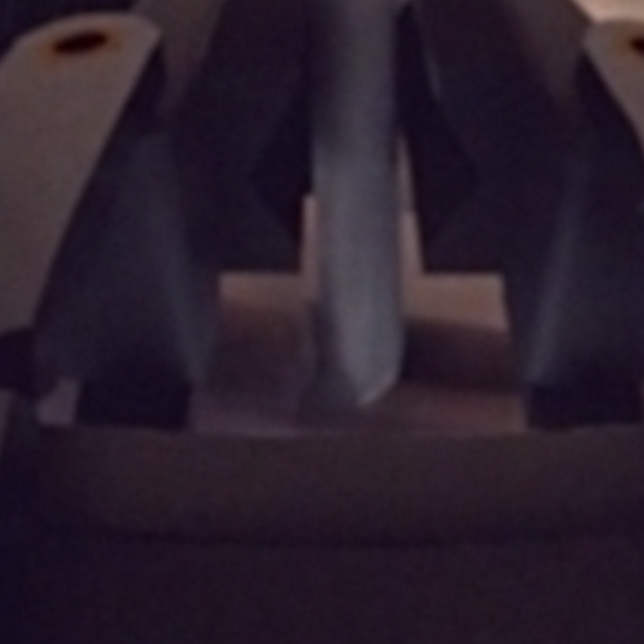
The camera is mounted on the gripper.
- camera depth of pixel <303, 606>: 25 mm
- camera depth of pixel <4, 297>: 29 mm
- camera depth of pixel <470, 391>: 98 mm
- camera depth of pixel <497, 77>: 56 mm
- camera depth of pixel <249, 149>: 61 mm
